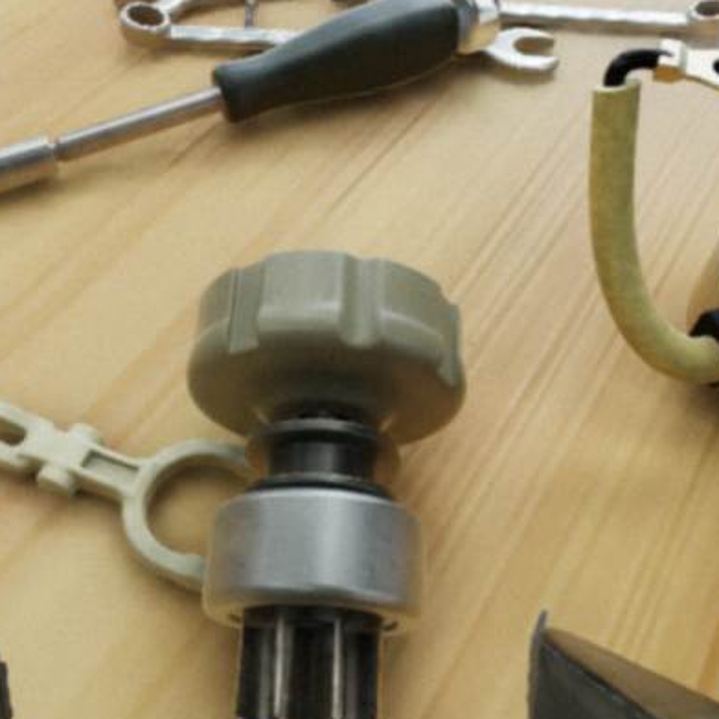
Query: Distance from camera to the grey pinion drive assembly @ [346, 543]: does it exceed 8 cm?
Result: yes
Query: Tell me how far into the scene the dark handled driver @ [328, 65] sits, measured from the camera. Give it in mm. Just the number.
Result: 269
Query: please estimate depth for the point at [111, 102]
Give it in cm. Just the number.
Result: 28.5
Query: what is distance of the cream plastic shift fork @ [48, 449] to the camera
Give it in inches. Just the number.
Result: 7.2
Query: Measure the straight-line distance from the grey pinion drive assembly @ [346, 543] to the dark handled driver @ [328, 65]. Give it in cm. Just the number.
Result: 18.7
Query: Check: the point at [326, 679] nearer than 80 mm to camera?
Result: no
